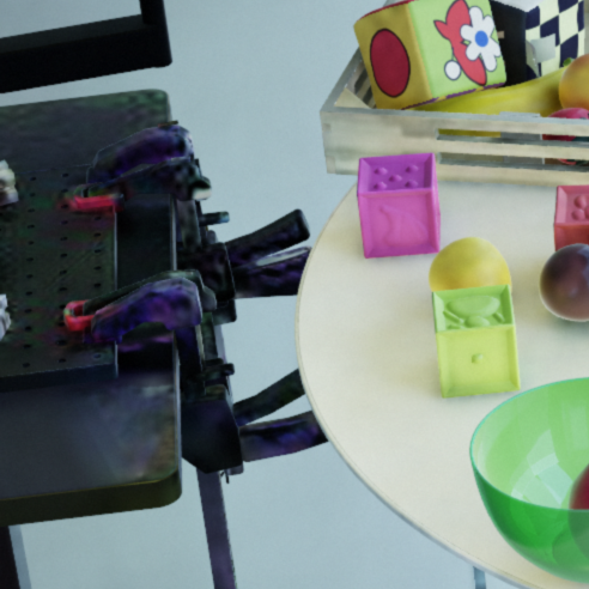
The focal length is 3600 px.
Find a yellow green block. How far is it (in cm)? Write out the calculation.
Location: (479, 311)
Edges: (470, 287), (481, 393)
Size in the image = √((481 − 470)² + (393 − 287)²) = 107 px
Real size ≈ 7.4 cm
Depth = focal length × real size / size in the image = 3600 × 7.4 / 107 = 249.0 cm
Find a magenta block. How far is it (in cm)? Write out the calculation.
Location: (402, 192)
Edges: (395, 155), (402, 256)
Size in the image = √((402 − 395)² + (256 − 155)²) = 101 px
Real size ≈ 7.5 cm
Depth = focal length × real size / size in the image = 3600 × 7.5 / 101 = 267.3 cm
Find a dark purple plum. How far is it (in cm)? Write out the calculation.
Location: (583, 273)
Edges: (578, 244), (578, 320)
Size in the image = 320 − 244 = 76 px
Real size ≈ 5.3 cm
Depth = focal length × real size / size in the image = 3600 × 5.3 / 76 = 251.1 cm
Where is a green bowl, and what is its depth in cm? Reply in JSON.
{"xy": [559, 430], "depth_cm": 230.5}
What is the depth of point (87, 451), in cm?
247.6
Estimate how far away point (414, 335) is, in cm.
251.0
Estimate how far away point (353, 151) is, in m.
2.700
